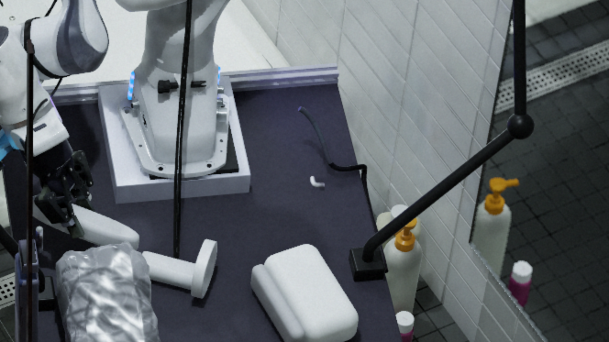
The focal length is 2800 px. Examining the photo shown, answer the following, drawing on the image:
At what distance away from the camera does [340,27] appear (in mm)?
5565

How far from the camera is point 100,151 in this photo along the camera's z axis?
15.149 ft

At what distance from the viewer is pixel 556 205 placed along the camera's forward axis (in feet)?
16.40

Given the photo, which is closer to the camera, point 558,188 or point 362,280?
point 362,280

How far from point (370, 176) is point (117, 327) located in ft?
4.89

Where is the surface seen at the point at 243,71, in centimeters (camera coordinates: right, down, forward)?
(-10.3, -16.7, 472.4)

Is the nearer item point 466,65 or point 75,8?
point 75,8

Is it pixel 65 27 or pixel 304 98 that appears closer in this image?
pixel 65 27

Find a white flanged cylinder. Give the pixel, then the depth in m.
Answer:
[206, 259], 4.375 m

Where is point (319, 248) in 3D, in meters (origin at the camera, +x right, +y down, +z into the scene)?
(0.024, 0.124, 4.521)

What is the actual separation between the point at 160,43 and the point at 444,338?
1.32 metres

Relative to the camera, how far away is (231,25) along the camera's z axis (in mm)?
6039

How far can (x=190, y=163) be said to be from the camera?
4.53 m

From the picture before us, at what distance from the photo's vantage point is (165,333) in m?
4.38

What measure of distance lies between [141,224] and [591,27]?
81.8cm

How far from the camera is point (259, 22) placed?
233.15 inches

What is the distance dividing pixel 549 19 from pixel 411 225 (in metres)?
0.69

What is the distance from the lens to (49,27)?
4.31m

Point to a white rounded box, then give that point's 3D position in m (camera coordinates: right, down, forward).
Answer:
[293, 276], at (-0.018, 0.165, 4.392)
